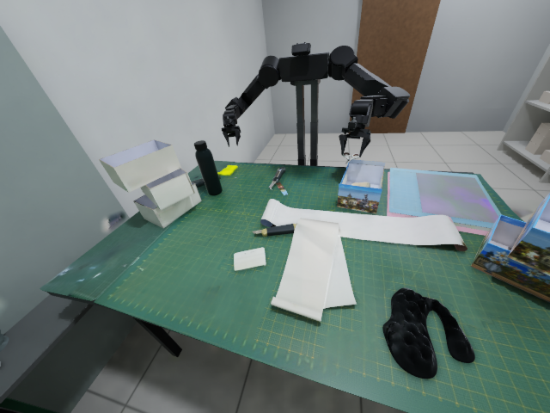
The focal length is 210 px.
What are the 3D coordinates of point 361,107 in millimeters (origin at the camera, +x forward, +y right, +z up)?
(799, 326, 374)

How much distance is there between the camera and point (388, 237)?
0.685 meters

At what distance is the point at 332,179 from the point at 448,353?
0.723 metres

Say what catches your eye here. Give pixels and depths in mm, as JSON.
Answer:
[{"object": "long white strip", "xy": [442, 233], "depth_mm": 646}, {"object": "white rectangular slab", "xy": [242, 257], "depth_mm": 676}, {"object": "plain cardboard box", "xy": [130, 170], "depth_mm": 699}, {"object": "curled white strip", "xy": [304, 261], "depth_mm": 640}]

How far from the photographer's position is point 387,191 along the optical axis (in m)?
0.889

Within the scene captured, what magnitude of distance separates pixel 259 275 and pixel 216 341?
19.3cm

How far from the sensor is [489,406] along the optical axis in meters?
0.366

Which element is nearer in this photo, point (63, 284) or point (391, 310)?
point (391, 310)

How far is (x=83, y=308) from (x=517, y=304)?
4.402 feet

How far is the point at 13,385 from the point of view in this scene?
63.6 cm

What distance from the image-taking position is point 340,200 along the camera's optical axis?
81.5cm

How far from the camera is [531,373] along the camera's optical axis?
0.394 meters

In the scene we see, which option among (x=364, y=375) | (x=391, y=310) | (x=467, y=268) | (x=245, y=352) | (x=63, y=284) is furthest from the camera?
(x=63, y=284)

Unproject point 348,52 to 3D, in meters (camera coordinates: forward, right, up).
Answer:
(1.075, 0.373, 0.783)

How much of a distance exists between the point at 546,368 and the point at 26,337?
1431 millimetres

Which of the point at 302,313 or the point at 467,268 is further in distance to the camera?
the point at 467,268

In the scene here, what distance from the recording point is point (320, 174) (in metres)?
1.058

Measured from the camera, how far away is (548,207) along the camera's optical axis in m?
0.540
